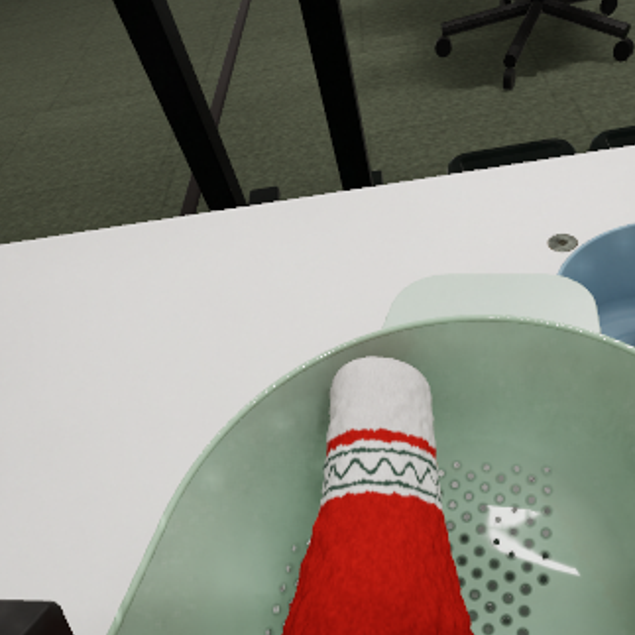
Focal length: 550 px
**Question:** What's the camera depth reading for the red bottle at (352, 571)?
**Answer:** 131 mm.

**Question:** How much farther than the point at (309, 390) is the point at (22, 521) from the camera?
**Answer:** 101 mm.

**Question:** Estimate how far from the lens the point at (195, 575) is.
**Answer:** 169 mm.

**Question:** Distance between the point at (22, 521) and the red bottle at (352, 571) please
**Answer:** 239 mm.

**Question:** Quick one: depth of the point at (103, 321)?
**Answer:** 415 mm.

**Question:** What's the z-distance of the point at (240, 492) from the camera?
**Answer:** 191 mm.

